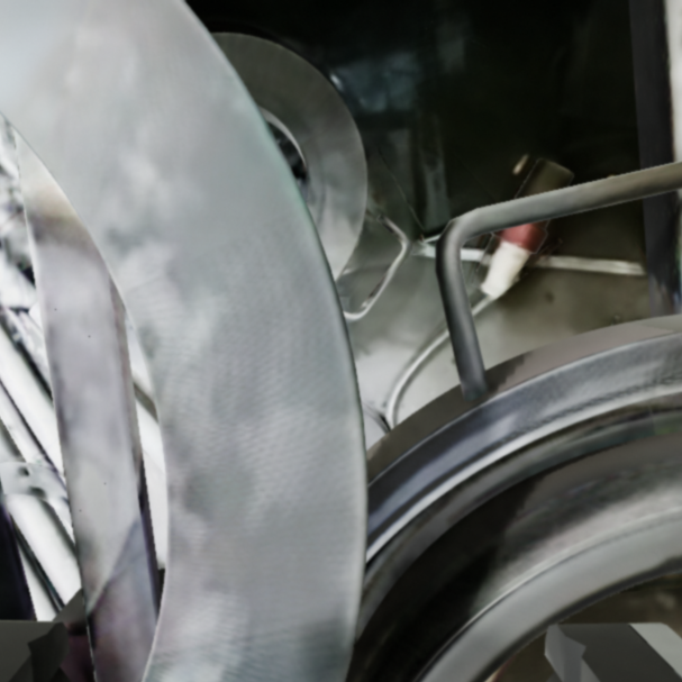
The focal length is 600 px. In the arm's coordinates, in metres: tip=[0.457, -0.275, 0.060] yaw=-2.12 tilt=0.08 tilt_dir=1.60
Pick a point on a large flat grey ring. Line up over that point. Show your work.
Large flat grey ring: pixel (234, 387)
Going straight down, the gripper lands at: (320, 534)
Gap right in the picture ~ -0.018 m
Gap up in the picture ~ 0.032 m
Picture right, in the arm's axes = (cos(yaw), sin(yaw)) = (cos(-2.12), sin(-2.12)) = (-0.522, -0.853)
Picture up, in the arm's axes = (-sin(yaw), cos(yaw)) = (0.853, -0.522)
Move = gap right * picture right + gap up * picture up = -0.018 * (-0.522, -0.853) + 0.032 * (0.853, -0.522) = (0.037, -0.001) m
New position = tip + move = (0.457, -0.275) + (0.037, -0.001) = (0.494, -0.276) m
Distance to move = sqrt(0.037**2 + (-0.001)**2) = 0.037 m
Lined up to begin with (within 0.02 m)? 0.037 >= 0.02, so no
